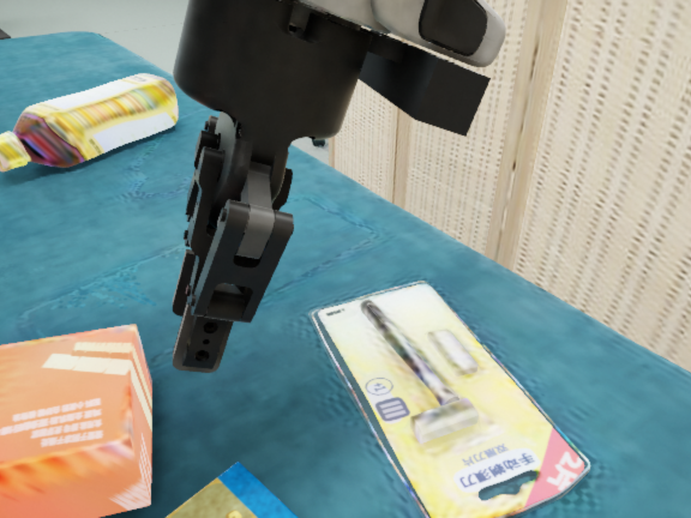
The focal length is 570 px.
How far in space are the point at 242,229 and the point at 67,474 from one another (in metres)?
0.16

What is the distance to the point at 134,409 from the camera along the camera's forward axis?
301 millimetres

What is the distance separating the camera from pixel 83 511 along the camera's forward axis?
11.36 inches

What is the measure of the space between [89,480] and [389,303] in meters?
0.23

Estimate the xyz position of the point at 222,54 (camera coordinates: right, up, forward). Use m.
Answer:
(-0.045, 0.076, 0.214)

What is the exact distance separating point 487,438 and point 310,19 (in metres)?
0.24

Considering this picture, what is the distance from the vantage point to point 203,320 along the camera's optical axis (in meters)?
0.26

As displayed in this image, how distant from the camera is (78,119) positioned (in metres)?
0.60

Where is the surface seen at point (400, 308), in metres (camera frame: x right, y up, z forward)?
(0.041, -0.037, 0.425)

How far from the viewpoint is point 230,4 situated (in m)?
0.21

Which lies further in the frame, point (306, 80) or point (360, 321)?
point (360, 321)

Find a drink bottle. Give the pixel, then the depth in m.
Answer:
(133, 108), 0.652 m

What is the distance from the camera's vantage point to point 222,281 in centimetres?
22.5

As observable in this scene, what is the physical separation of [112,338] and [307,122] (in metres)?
0.19

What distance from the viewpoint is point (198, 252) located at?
248 mm

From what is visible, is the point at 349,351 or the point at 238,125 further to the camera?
the point at 349,351

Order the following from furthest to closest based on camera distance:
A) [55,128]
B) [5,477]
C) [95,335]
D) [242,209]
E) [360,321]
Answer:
[55,128]
[360,321]
[95,335]
[5,477]
[242,209]

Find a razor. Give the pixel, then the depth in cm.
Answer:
[443, 415], 32.2 cm

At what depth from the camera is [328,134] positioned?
242 millimetres
